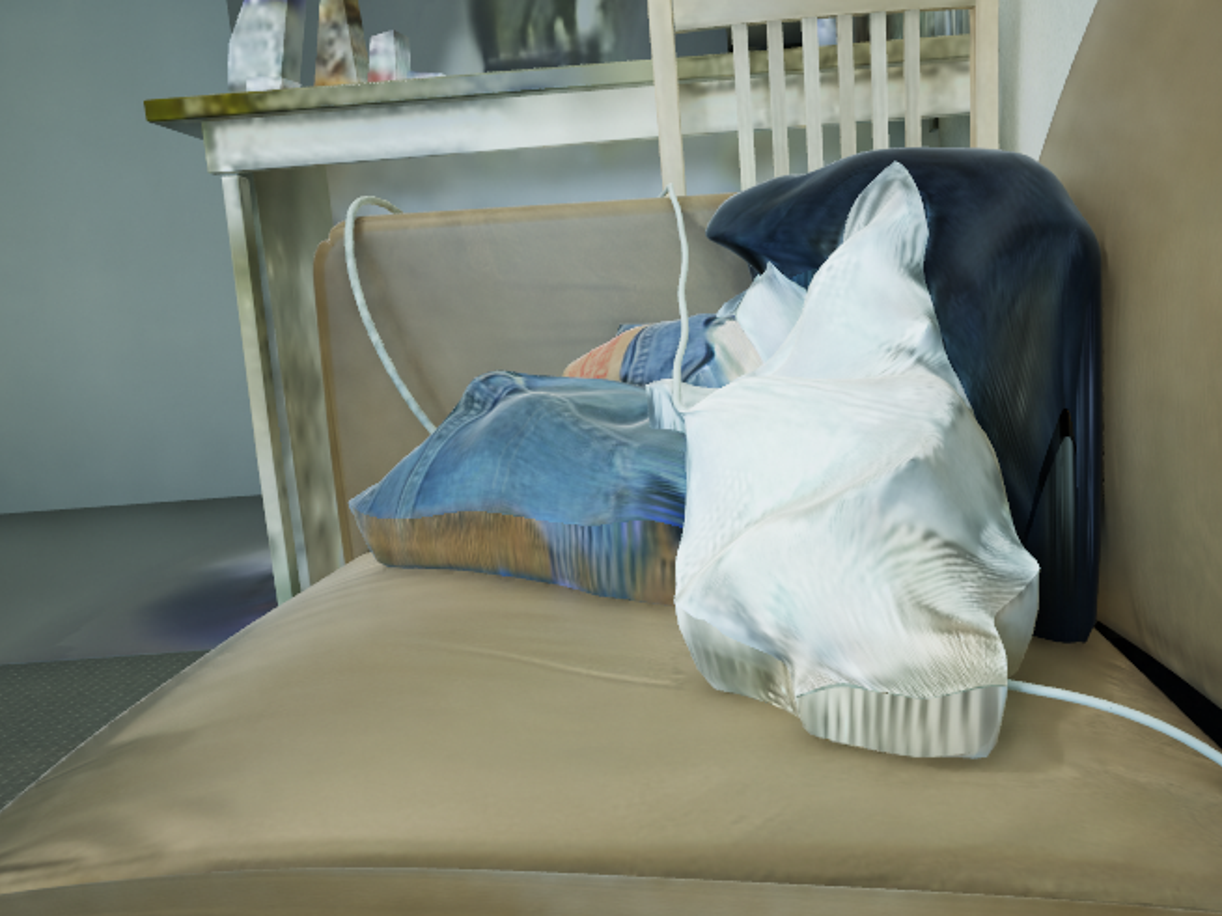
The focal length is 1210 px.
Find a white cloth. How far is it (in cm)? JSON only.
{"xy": [838, 590], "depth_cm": 47.7}
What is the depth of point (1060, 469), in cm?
64.0
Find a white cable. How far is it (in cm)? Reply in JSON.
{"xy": [375, 338], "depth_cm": 87.4}
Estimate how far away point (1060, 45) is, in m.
1.48
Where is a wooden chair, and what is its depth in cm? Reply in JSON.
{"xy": [670, 165], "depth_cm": 167.9}
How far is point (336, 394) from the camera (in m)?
0.94
